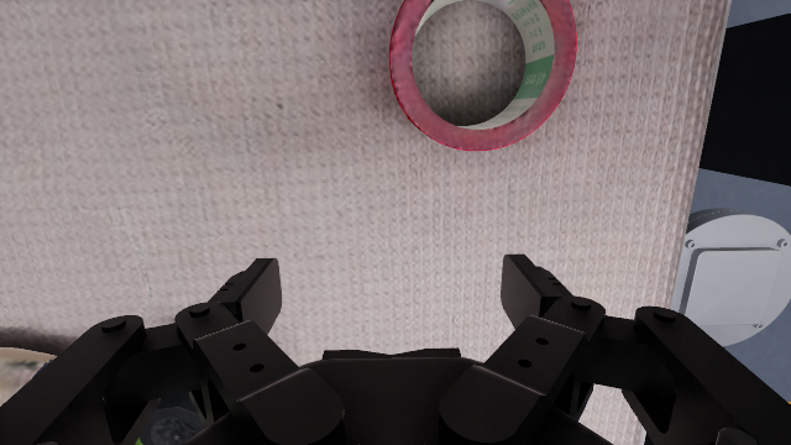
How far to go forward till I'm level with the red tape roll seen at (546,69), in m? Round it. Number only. 0.08
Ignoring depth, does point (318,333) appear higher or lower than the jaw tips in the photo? Lower
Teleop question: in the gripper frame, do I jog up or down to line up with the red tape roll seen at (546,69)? up
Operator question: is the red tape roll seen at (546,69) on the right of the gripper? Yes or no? Yes
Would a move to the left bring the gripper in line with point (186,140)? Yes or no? Yes
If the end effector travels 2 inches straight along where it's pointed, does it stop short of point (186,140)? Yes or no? Yes
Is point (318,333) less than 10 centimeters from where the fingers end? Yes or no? No
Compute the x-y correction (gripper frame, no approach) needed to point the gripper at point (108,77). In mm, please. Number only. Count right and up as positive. [-182, 82]
